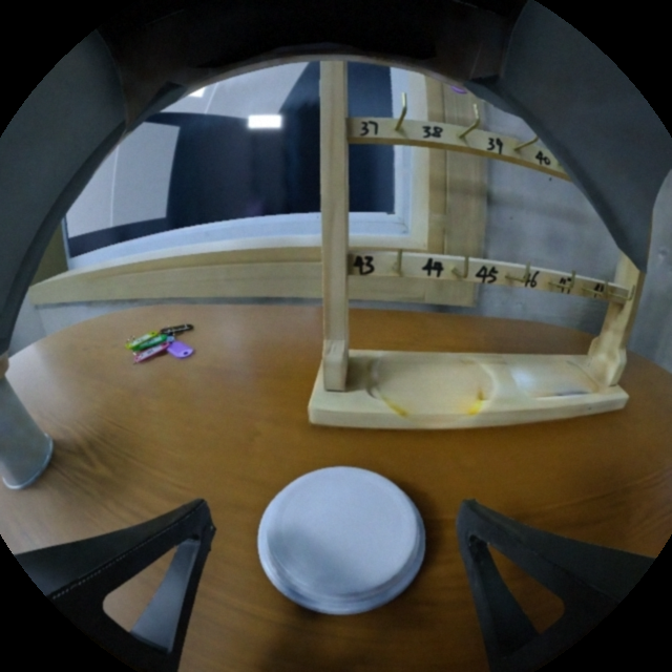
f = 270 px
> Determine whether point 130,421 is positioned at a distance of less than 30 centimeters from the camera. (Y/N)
Y
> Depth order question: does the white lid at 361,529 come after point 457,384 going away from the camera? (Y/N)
N
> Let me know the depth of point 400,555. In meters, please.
It's about 0.081 meters away.
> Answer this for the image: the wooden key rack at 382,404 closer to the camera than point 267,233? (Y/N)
Y
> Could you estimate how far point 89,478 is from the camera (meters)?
It's about 0.110 meters away.
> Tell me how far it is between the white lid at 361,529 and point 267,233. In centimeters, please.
It's about 59.9 centimeters.
